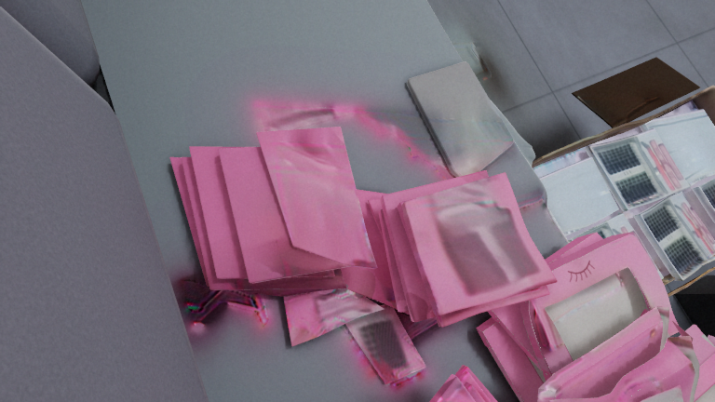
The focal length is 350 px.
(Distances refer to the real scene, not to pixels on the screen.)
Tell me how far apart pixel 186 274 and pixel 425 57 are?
1.943 ft

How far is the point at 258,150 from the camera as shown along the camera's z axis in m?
0.53

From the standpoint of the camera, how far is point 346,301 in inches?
21.85

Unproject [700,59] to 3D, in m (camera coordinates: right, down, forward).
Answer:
(1.318, -0.545, 1.352)

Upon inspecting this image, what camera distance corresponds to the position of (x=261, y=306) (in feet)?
1.81

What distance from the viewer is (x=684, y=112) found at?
901mm

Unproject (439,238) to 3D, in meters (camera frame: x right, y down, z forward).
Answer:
(0.111, 0.051, 0.473)

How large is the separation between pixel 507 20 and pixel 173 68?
1.21 metres

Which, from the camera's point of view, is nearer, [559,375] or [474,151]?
[559,375]

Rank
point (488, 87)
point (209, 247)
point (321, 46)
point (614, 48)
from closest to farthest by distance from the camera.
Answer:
point (209, 247) → point (321, 46) → point (488, 87) → point (614, 48)

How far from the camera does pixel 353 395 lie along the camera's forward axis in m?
0.53

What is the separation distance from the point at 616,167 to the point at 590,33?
2.710 feet

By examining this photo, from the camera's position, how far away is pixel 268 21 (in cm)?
69.4

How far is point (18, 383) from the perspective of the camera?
218 mm

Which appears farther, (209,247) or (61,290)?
(209,247)

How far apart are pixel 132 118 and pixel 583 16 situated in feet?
5.17

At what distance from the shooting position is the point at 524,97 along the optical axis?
1.24 m

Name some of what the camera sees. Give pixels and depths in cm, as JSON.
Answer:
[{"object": "pink box", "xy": [473, 255], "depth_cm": 46.7}, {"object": "lash tray", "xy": [677, 253], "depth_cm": 77.1}, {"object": "brown panel", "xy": [647, 94], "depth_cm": 87.7}]
